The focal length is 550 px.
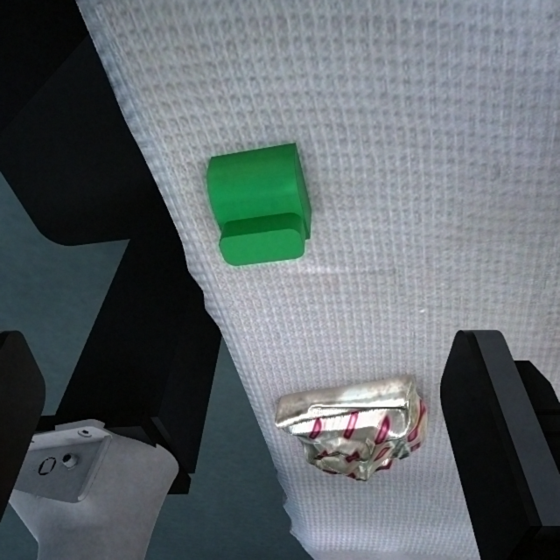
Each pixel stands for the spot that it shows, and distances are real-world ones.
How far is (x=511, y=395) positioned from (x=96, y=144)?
3.535 feet

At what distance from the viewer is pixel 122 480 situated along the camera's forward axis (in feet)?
2.023

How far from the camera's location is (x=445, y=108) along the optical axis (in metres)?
0.354

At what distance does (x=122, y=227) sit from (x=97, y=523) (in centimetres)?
73.0

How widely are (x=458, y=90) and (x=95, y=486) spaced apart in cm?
53.0

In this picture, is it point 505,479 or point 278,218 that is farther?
point 278,218

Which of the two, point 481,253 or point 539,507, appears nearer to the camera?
point 539,507

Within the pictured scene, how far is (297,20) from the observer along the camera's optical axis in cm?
32.3

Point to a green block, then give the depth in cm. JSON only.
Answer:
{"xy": [255, 220], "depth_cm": 38.0}

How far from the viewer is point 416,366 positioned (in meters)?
0.539

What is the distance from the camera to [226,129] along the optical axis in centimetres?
37.6

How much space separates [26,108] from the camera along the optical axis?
1009 millimetres

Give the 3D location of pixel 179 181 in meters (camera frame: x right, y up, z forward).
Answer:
(-0.075, 0.074, 0.409)

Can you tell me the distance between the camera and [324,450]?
0.589m

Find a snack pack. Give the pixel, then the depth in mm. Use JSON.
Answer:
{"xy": [375, 409], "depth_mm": 558}

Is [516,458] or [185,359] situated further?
[185,359]

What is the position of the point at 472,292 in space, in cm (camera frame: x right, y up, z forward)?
(16.4, -1.1, 46.5)

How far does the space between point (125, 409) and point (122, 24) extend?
1.526 feet

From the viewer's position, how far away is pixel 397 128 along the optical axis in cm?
36.6
